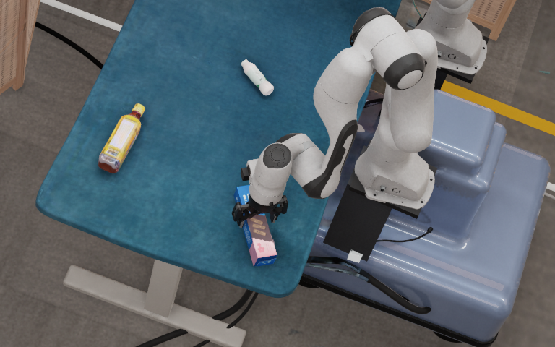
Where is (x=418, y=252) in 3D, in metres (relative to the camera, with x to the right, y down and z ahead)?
(0.415, 0.234, 4.716)

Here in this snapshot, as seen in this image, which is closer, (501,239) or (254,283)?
(254,283)

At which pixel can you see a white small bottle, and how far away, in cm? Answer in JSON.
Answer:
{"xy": [254, 77], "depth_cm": 446.4}

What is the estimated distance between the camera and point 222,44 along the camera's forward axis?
14.901ft

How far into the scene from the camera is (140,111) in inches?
170.47

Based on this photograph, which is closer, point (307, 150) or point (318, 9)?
point (307, 150)

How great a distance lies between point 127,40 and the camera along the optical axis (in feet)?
14.73

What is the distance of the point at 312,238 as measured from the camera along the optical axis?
4267 millimetres

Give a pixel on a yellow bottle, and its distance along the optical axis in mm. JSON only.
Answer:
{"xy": [128, 124], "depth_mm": 4281}

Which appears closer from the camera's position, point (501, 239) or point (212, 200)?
point (212, 200)

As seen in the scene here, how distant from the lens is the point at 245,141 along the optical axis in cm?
438.8

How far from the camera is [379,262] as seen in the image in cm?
468.3

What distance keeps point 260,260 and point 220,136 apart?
40.5 centimetres

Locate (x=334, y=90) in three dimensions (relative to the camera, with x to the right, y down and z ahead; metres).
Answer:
(0.135, -0.198, 3.811)

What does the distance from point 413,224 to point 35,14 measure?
1.47 meters

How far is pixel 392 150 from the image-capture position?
4.21 metres

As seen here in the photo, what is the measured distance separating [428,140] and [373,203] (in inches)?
16.14

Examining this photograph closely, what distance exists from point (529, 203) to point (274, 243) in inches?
40.95

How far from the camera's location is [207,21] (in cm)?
457.4
